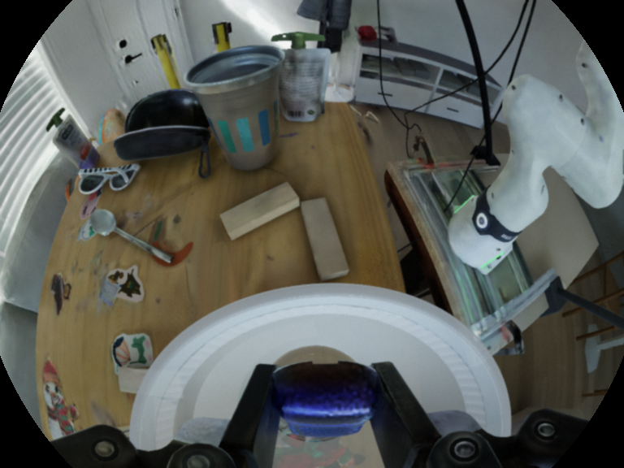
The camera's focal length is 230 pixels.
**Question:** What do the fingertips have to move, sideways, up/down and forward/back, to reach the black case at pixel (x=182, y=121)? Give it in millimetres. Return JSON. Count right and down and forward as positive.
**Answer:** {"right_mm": -199, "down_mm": -223, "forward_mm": 212}

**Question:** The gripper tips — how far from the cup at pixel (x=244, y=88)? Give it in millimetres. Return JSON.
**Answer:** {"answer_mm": 198}

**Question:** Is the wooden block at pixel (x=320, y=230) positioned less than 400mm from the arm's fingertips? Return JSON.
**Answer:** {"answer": true}

